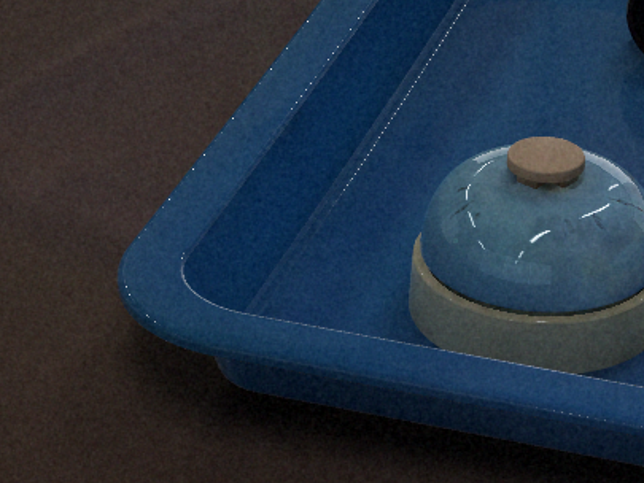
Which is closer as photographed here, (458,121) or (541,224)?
(541,224)

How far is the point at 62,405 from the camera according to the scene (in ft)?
2.399

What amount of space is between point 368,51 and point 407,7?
0.038 metres

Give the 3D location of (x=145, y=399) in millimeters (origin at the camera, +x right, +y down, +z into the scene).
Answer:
(-44, 39, 734)

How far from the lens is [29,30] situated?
0.913 metres

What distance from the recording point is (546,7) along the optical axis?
0.924m

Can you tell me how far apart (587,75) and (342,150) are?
9.6 centimetres

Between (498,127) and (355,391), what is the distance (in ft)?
0.513

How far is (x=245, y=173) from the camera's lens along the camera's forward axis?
0.771 meters

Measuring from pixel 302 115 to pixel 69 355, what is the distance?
102 millimetres

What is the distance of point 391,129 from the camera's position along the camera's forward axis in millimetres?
851

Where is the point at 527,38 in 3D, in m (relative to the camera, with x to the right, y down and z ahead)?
(0.063, -0.062, 0.904)

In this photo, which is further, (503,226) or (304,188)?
(304,188)

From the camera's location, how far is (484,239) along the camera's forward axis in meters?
0.732

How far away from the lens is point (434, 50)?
2.937 feet

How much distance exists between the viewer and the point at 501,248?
28.74 inches

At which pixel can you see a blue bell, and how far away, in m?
(587, 264), 0.729 m

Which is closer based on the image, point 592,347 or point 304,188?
point 592,347
